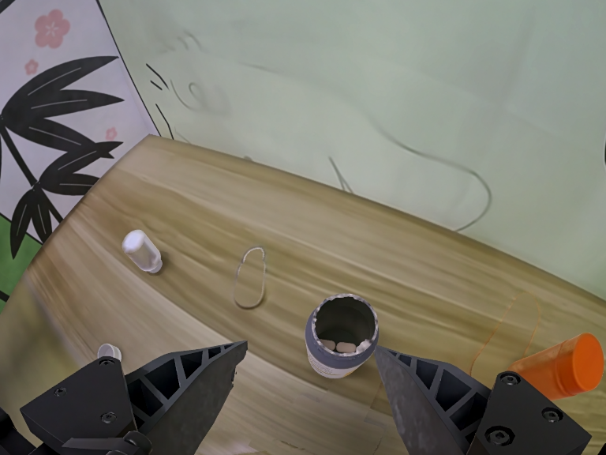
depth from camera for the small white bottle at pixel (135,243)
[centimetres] 26.1 cm.
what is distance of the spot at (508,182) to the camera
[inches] 8.8 in.
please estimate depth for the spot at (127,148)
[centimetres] 46.6 cm.
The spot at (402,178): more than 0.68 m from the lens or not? No.
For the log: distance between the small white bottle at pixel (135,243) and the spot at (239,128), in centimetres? 21.3 cm.
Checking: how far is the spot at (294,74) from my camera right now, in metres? 0.258 m.
